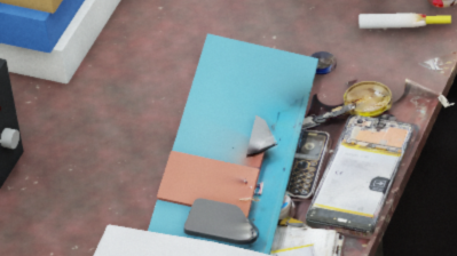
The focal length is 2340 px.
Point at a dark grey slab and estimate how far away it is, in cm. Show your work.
Location: (227, 216)
Edge pixels: (187, 215), (253, 228)
Size in pixels = √((253 - 187)² + (228 - 215)²) = 67 px
True size ≈ 6.7 cm
Depth = focal length × true size / size in pixels = 2340 × 6.7 / 67 = 234.0 cm
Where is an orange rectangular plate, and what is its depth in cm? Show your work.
Location: (219, 184)
Edge pixels: (163, 174), (254, 194)
Size in pixels = √((254 - 163)² + (194 - 174)²) = 93 px
True size ≈ 9.5 cm
Depth = focal length × true size / size in pixels = 2340 × 9.5 / 93 = 239.0 cm
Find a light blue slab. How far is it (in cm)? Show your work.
Location: (258, 78)
Edge pixels: (177, 131), (293, 159)
Size in pixels = √((293 - 177)² + (159 - 131)²) = 119 px
True size ≈ 12.5 cm
Depth = focal length × true size / size in pixels = 2340 × 12.5 / 119 = 245.8 cm
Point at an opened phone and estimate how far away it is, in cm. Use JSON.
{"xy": [363, 184], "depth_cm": 242.7}
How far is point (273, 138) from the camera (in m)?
2.451
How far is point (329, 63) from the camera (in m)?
2.576
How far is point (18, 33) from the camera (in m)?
2.538
